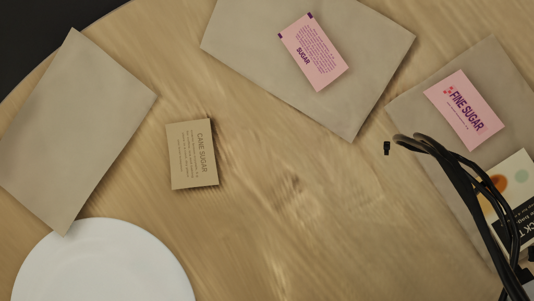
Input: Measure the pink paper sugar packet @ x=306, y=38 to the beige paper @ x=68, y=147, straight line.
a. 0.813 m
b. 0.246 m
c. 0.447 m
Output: b. 0.246 m
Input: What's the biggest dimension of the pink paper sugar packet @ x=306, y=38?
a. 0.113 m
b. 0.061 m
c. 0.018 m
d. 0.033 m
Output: b. 0.061 m
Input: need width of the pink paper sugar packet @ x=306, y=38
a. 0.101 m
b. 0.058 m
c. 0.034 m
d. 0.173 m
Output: c. 0.034 m
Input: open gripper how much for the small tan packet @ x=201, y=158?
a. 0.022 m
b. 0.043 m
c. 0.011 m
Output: b. 0.043 m
